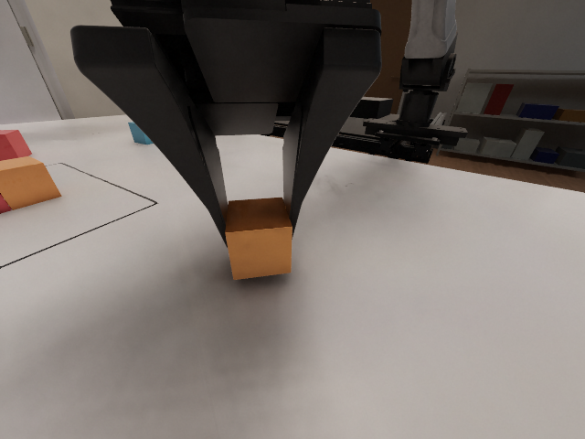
how far away is the orange block at [262, 237] from the spot at pixel [571, 433]
1: 78mm
2: 164mm
2
The spot at pixel [88, 100] is how far from the spot at pixel [101, 191]?
1: 1415mm
2: 813mm
3: 2463mm
4: 467mm
1
what is distance of the orange block at [262, 237] to the camera
1: 267mm
2: 136mm
3: 35mm
4: 69mm
2
